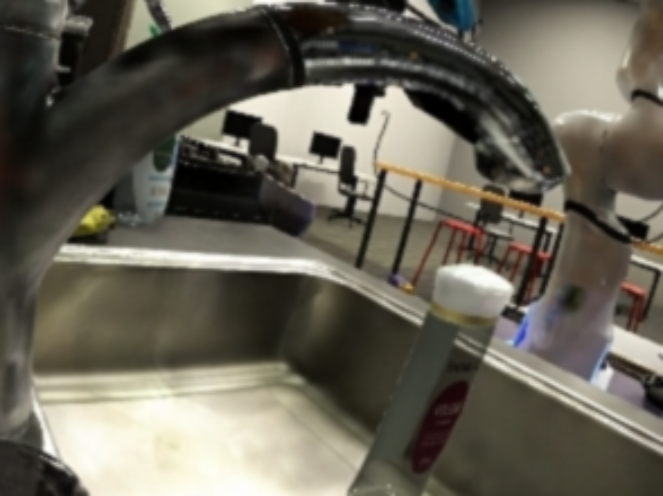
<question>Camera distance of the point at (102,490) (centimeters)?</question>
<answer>approximately 31.6 cm</answer>
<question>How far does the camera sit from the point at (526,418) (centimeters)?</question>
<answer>approximately 40.5 cm</answer>
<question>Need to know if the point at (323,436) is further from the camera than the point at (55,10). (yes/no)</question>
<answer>yes</answer>
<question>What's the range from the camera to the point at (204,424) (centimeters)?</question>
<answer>approximately 44.3 cm</answer>
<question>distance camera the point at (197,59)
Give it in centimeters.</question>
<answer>approximately 14.3 cm</answer>
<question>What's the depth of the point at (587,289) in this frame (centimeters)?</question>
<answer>approximately 64.3 cm</answer>
